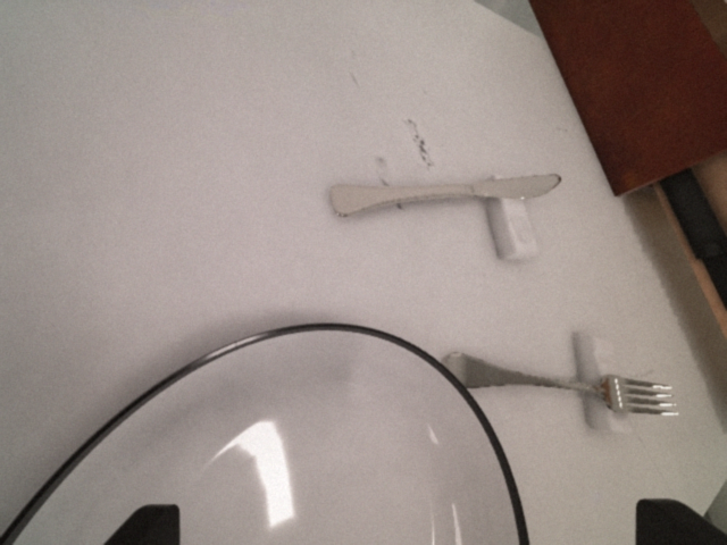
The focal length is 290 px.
Q: Identify the one closer to the camera: the silver fork at (475, 368) or the spot at (76, 486).
A: The spot at (76, 486)
Q: So how far away from us is the silver knife at (362, 196) in this picture?
A: 181 millimeters
Q: How far into the scene is the spot at (83, 476), counting from the camera?
A: 80 millimeters
Q: How far away does the spot at (698, 145) sit from the point where this was shot?
A: 313 millimeters
Q: Between the spot at (437, 430) and the spot at (272, 483), what's closest to the camera?
A: The spot at (272, 483)
